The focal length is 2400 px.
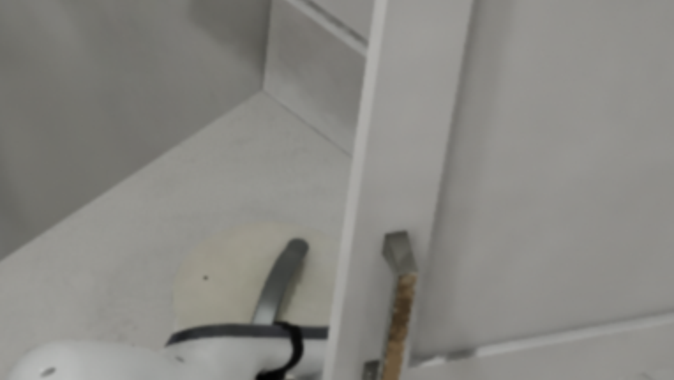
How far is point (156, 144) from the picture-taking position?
2.95m

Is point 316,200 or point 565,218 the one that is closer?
point 565,218

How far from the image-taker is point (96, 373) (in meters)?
1.75

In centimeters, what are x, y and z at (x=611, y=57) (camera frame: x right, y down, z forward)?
(17.4, -8.4, 151.8)

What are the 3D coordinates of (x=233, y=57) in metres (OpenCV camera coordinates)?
(-0.117, -0.151, 2.735)

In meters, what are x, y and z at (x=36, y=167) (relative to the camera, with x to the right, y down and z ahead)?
(-0.398, -0.030, 3.192)

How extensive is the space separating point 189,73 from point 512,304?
1.20 meters

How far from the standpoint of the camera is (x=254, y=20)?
2669 millimetres

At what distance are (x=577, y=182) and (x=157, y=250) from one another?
0.99 metres

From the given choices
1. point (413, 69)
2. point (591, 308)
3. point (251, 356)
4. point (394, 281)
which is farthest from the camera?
point (251, 356)

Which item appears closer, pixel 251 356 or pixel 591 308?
pixel 591 308

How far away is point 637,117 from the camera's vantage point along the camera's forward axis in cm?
156.9

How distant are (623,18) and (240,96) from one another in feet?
4.27

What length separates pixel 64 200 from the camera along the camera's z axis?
10.444 feet

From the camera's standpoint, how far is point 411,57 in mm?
1452

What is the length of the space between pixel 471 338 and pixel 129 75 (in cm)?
129.1

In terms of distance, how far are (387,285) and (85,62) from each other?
1.42m

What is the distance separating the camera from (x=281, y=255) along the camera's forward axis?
234.5 centimetres

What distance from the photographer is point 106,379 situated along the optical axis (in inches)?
68.86

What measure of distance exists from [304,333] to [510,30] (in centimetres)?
54.1

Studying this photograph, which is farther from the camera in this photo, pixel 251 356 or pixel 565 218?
pixel 251 356

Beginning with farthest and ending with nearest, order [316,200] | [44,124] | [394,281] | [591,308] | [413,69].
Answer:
[44,124] → [316,200] → [591,308] → [394,281] → [413,69]

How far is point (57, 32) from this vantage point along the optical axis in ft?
9.78
